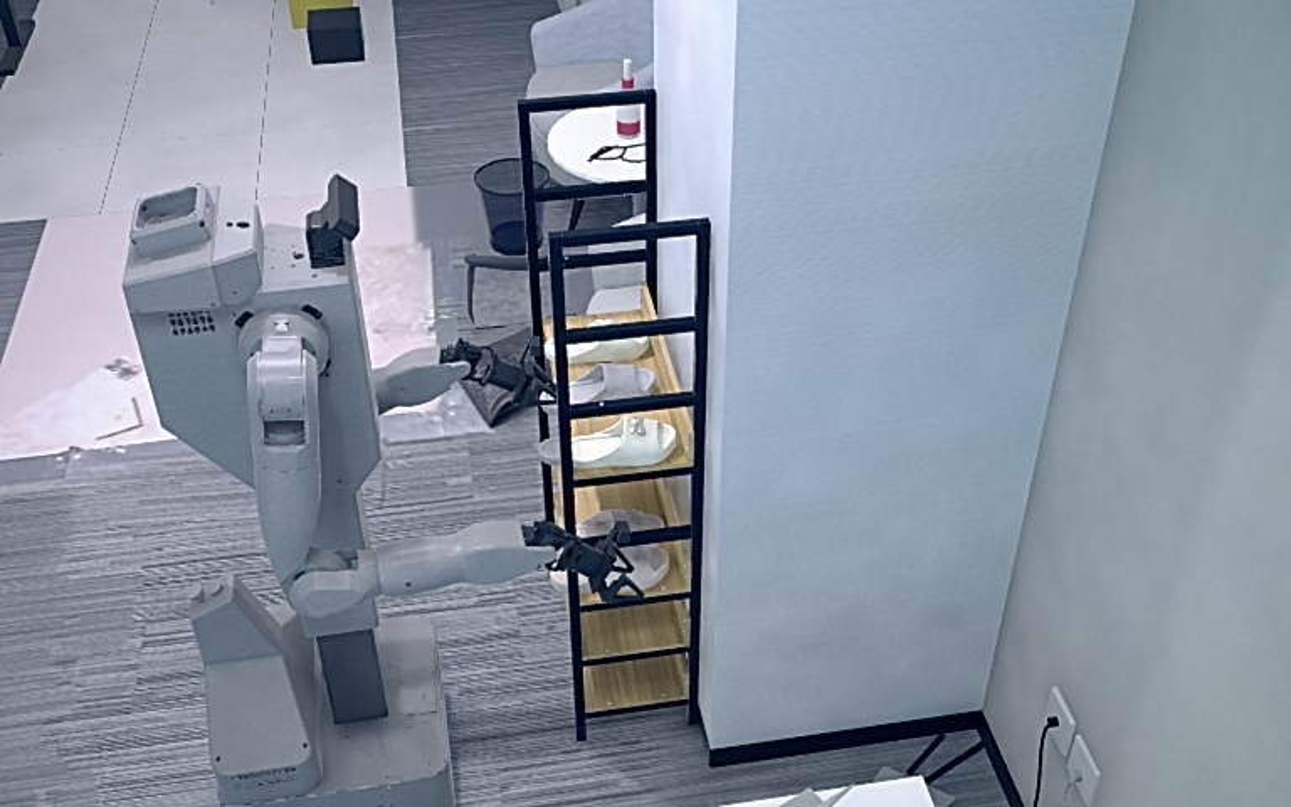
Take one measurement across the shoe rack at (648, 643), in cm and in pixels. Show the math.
Physical span ≈ 30.4 cm
Edges: (558, 418), (705, 408)
Apparent span = √((705 − 558)² + (418 − 408)²) = 147 px
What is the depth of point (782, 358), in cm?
265.2
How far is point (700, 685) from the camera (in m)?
3.385
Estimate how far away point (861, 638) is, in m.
3.183
